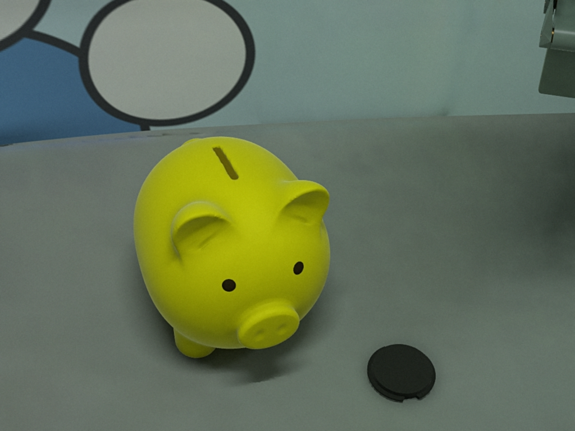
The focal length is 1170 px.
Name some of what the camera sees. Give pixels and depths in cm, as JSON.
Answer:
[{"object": "black stopper", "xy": [401, 375], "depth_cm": 58.1}, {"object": "yellow piggy bank", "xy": [210, 218], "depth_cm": 51.5}]

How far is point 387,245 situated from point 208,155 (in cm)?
13.9

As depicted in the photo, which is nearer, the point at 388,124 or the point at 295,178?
the point at 295,178

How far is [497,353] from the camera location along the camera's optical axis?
602 mm

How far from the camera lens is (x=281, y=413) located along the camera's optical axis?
0.57m

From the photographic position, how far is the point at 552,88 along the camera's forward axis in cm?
52.3

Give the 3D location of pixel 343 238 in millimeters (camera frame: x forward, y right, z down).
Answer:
(648, 31, 13)

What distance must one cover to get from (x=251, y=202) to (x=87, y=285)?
0.411ft

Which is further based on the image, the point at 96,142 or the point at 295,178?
the point at 96,142

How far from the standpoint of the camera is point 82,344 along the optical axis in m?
0.58

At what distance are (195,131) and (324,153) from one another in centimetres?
7.8

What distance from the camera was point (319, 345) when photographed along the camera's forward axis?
1.957ft

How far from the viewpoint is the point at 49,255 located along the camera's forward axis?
622 millimetres

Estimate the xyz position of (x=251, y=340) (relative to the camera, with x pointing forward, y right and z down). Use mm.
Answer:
(540, -16, 58)

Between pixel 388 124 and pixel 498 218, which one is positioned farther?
pixel 388 124

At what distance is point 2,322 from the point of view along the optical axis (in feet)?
1.93

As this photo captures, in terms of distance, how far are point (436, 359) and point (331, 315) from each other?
59 millimetres

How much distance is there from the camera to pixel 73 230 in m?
0.64
